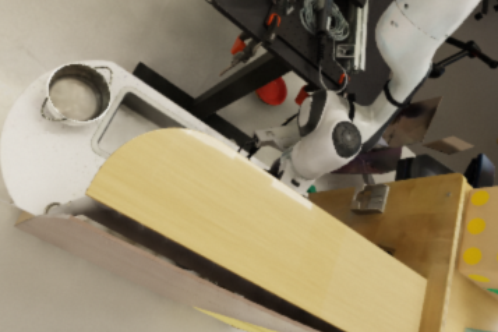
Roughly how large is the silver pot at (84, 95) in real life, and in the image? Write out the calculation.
Real span ≈ 13.7 cm
Edges: (46, 89), (111, 100)
Span in the image = √((111 − 46)² + (100 − 89)²) = 66 px
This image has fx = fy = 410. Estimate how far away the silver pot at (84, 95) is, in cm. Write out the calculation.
Depth = focal length × real span / span in the image = 410 × 13.7 / 66 = 85.1 cm
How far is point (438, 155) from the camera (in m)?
2.580
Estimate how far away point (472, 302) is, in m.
0.792
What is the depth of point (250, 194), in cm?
59.3
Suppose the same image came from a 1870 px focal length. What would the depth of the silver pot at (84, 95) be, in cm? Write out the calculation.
Depth = focal length × real span / span in the image = 1870 × 13.7 / 66 = 388.2 cm
